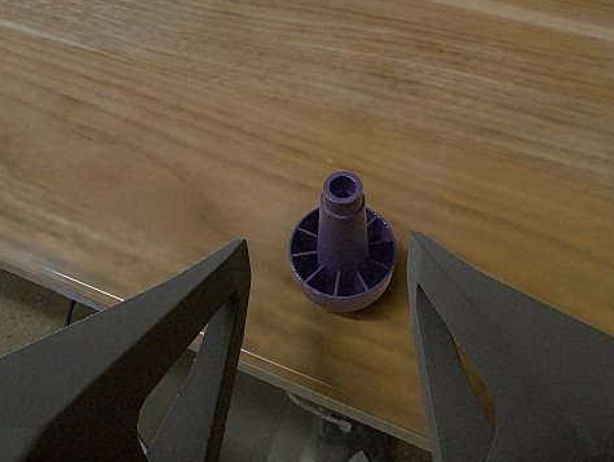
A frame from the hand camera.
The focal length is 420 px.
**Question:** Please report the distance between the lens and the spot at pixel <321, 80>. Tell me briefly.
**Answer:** Around 20.4 centimetres.

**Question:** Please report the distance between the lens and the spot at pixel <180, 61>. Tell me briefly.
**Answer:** Around 21.7 centimetres.

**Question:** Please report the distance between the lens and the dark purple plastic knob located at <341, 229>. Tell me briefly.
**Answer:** Around 11.8 centimetres.

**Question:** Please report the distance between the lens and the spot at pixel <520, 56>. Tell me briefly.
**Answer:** Around 20.5 centimetres.

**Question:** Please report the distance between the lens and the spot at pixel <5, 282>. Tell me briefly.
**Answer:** Around 115.7 centimetres.

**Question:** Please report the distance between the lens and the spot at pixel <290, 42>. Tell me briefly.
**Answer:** Around 22.0 centimetres.

